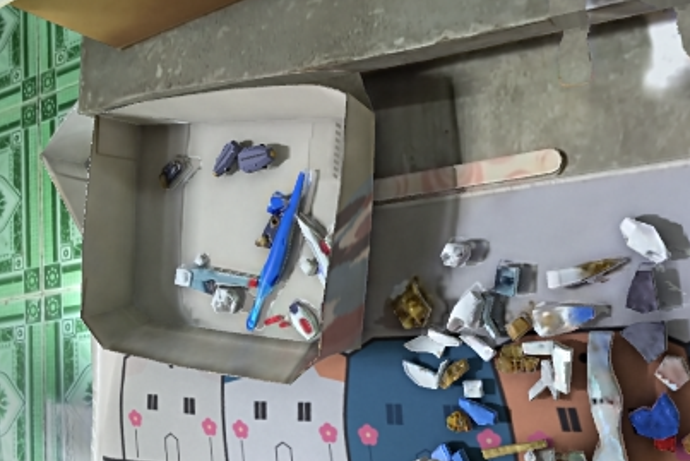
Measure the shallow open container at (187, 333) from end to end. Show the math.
Physical size ≈ 18.1 cm
Edges: (215, 373), (237, 89)
Size in the image = √((237 − 215)² + (373 − 89)²) = 285 px
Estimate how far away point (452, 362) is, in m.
0.35
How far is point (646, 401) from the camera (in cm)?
30.6
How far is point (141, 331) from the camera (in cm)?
44.1
